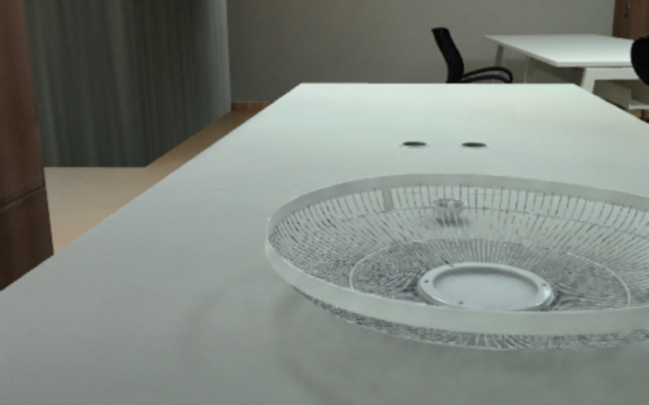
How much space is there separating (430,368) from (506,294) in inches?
6.88

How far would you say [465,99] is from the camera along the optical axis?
2.252 metres

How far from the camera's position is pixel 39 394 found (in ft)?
1.885

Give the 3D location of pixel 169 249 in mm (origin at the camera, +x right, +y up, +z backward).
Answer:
(-192, -59, -907)

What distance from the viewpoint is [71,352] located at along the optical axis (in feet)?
2.109

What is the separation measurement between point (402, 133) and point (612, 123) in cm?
53.6

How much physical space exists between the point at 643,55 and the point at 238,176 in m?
0.712

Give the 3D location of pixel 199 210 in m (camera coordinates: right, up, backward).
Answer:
(-0.183, -0.012, -1.076)

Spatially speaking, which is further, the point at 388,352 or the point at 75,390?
the point at 388,352

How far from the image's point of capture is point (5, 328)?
692 mm

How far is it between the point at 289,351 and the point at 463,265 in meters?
0.255

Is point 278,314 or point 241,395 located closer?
point 241,395

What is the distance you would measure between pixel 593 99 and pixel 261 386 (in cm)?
190.9

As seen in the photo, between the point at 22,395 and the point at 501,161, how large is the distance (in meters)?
1.016

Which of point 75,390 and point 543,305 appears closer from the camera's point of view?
point 75,390

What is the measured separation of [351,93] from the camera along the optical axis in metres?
2.436

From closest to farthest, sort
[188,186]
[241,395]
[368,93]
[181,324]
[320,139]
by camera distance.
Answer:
[241,395] → [181,324] → [188,186] → [320,139] → [368,93]

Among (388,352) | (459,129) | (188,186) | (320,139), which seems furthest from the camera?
(459,129)

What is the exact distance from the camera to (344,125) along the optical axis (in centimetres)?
179.5

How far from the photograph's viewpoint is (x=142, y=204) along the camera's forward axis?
1.113 m

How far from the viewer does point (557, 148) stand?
4.906 ft

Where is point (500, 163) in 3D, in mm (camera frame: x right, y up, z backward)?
(326, 72, -1363)

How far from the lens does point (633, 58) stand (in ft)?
2.616
